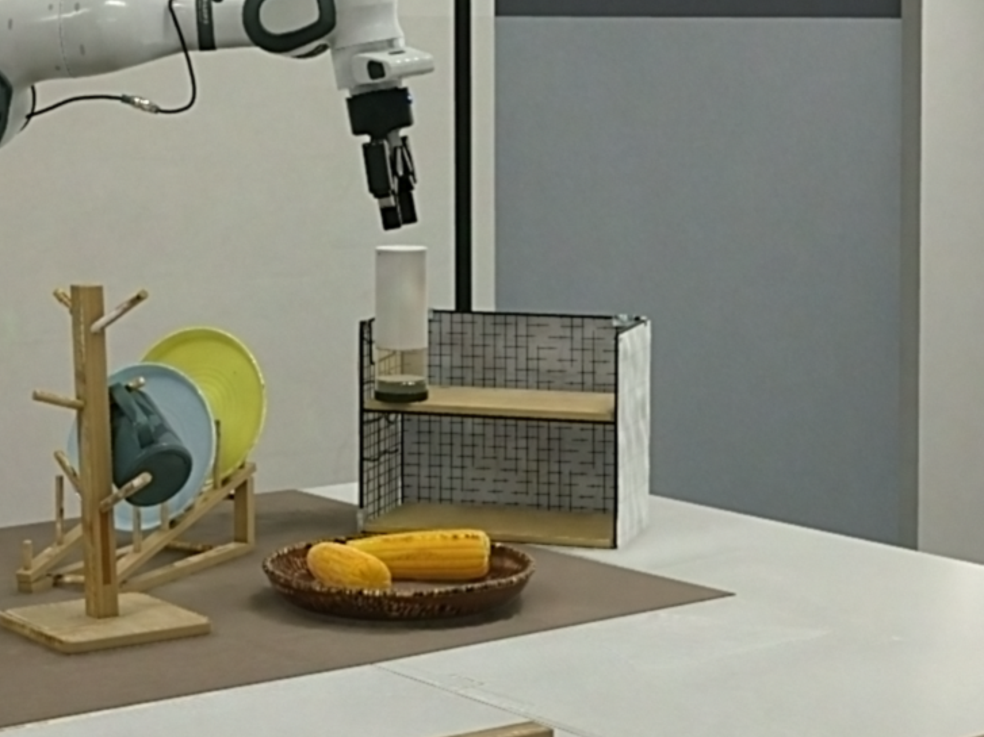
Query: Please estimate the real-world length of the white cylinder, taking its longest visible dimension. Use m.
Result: 0.18m
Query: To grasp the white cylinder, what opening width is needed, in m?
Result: 0.06m
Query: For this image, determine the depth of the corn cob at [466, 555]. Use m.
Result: 2.65m
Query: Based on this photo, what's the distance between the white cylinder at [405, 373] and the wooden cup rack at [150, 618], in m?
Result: 0.57m
